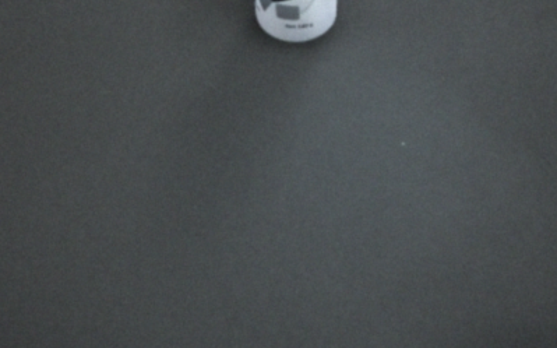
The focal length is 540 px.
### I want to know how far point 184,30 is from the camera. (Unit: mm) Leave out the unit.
357

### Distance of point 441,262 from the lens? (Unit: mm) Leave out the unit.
270

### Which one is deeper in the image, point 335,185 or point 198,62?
point 198,62

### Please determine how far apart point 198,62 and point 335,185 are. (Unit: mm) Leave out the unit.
120

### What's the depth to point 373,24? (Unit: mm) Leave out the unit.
352

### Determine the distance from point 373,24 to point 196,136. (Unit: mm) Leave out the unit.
138

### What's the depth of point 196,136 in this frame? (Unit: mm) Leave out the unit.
316

